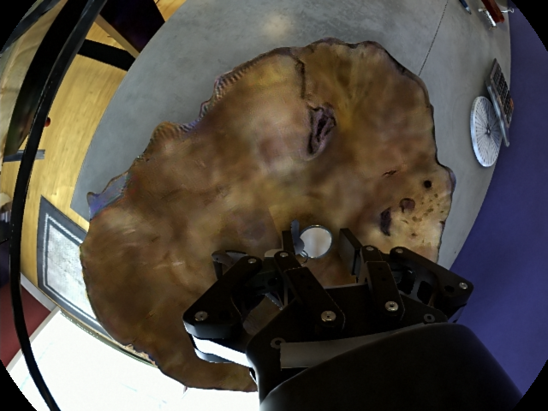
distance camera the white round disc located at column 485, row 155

The range from the camera to the white round disc located at column 485, row 155 is 7.7 inches.

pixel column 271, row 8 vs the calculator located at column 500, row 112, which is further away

Between pixel column 271, row 8 and the calculator located at column 500, row 112, the one lying at greater depth is the calculator located at column 500, row 112.

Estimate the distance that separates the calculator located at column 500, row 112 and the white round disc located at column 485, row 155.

The distance of the calculator located at column 500, row 112 from the white round disc located at column 485, row 155 is about 2.8 inches.

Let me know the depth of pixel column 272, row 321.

Pixel column 272, row 321 has a depth from the camera of 3.0 inches.

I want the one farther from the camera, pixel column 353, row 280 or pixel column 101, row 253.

Between pixel column 353, row 280 and pixel column 101, row 253, the object deeper in the scene is pixel column 353, row 280.

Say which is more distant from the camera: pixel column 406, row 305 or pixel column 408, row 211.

Of the pair pixel column 406, row 305 and pixel column 408, row 211, the one farther out is pixel column 408, row 211.

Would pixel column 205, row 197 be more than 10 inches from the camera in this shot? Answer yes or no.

no

